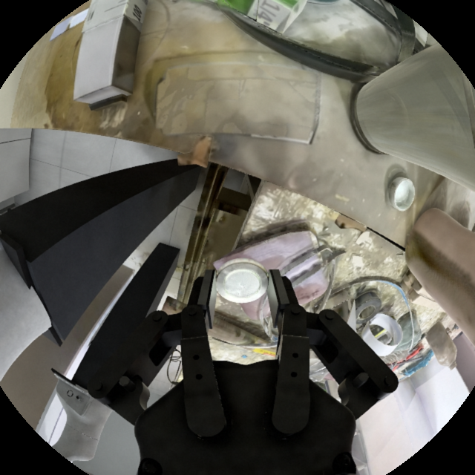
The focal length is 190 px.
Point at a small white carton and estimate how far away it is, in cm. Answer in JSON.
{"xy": [104, 87], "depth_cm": 7.4}
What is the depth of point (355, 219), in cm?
14.0
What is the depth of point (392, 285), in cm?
26.5
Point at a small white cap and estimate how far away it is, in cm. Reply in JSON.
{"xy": [229, 286], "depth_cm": 13.3}
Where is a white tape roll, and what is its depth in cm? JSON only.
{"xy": [391, 326], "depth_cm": 28.4}
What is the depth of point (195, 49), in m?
0.087
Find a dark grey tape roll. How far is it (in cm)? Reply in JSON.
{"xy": [372, 307], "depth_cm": 27.5}
